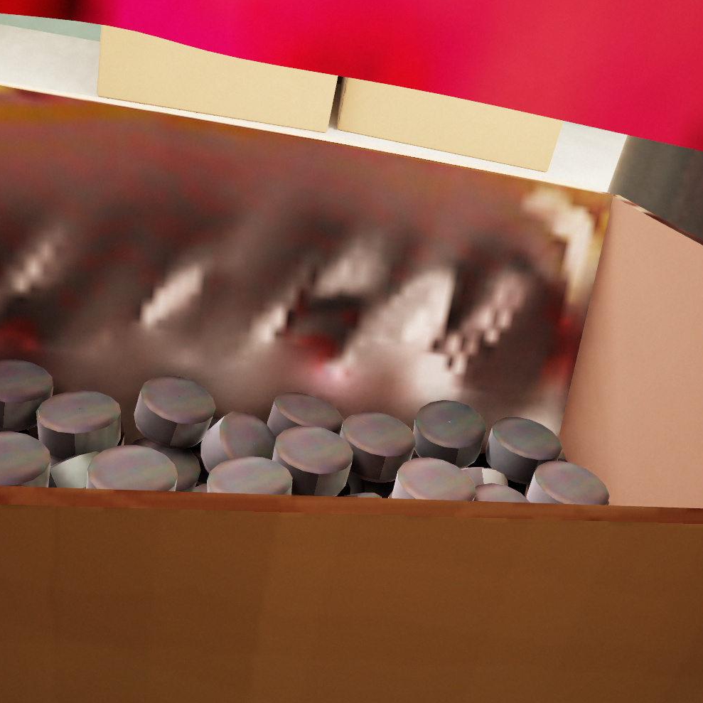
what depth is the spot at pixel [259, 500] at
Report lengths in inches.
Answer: roughly 6.9 inches
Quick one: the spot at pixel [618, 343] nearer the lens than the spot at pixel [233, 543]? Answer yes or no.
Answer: no
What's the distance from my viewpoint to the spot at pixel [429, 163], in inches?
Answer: roughly 16.1 inches
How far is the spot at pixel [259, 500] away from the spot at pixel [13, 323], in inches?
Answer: roughly 10.6 inches
